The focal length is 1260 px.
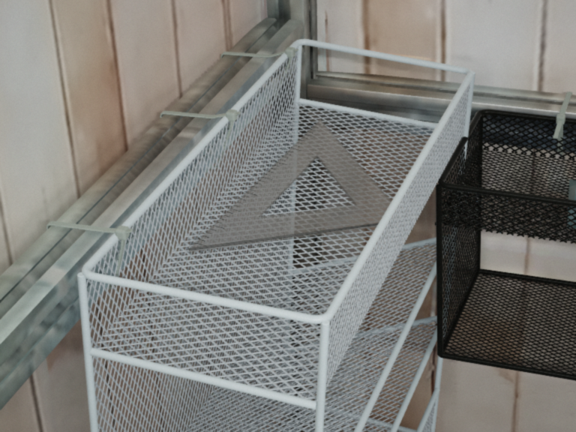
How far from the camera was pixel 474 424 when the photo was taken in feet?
3.347

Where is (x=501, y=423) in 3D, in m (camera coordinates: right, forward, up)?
(0.172, 1.011, -0.167)

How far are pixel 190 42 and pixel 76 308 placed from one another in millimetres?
235

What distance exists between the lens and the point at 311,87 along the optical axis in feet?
2.903

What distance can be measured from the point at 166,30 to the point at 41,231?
16.3cm

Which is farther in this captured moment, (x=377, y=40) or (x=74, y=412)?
(x=377, y=40)

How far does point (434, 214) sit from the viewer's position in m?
0.937

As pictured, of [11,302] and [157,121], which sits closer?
[11,302]

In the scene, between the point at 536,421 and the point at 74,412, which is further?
the point at 536,421

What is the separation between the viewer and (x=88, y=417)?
2.350ft

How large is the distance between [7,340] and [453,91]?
43.4 centimetres

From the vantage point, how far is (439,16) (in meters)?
0.862

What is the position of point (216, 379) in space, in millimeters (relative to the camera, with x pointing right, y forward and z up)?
(-33, 587, -76)

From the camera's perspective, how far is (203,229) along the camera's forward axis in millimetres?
699

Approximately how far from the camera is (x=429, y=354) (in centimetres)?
83.9

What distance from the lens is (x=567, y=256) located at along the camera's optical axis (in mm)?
922

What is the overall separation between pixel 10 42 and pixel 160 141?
0.465 ft
